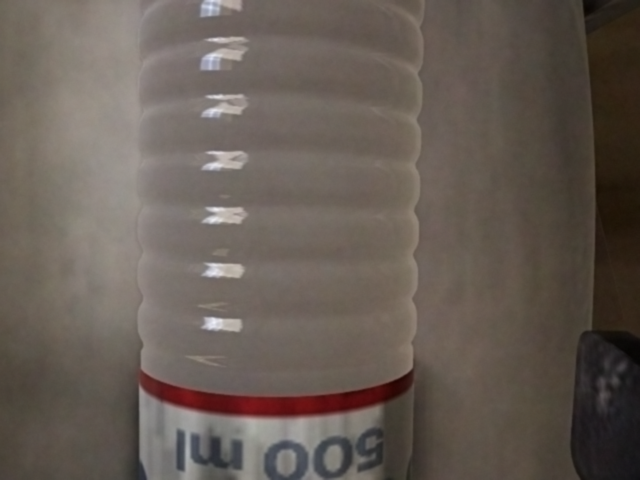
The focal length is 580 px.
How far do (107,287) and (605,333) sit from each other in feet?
0.334

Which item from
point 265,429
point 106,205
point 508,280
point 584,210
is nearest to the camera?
point 265,429

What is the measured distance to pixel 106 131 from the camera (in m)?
0.131

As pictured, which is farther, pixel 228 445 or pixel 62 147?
pixel 62 147

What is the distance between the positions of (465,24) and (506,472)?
0.386 ft

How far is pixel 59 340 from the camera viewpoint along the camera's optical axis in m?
0.133

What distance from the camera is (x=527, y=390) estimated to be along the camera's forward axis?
0.157 metres

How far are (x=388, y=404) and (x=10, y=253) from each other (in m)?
0.092

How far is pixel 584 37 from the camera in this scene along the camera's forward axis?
0.623 feet

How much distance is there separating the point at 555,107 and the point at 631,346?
10.6 cm

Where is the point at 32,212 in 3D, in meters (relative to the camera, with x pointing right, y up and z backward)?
(-0.066, 0.006, -0.133)

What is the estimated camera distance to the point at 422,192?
0.468 ft

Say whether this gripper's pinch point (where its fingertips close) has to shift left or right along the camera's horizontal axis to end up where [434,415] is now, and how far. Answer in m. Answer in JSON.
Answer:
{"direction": "right", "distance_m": 0.035}

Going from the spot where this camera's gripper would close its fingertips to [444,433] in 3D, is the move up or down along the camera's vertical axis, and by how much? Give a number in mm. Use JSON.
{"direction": "down", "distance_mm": 28}

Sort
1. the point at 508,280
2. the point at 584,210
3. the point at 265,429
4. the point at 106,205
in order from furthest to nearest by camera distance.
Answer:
the point at 584,210, the point at 508,280, the point at 106,205, the point at 265,429

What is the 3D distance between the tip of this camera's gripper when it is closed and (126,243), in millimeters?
54

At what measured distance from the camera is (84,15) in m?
0.129

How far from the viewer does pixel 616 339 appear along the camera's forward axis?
7.7 cm

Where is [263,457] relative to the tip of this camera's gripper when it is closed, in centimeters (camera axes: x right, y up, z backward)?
(-0.5, -2.1, -1.1)

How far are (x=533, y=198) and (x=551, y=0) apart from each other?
57mm

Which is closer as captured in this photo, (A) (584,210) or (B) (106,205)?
(B) (106,205)

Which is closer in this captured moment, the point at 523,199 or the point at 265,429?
the point at 265,429

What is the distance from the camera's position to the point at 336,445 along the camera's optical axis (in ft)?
0.371

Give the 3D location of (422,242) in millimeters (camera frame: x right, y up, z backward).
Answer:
(25, -1, -143)

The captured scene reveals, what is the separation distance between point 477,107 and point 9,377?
13.0 centimetres

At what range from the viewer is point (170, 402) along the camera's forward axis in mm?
117

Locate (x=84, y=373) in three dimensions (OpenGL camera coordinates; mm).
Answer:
(-53, -30, -131)
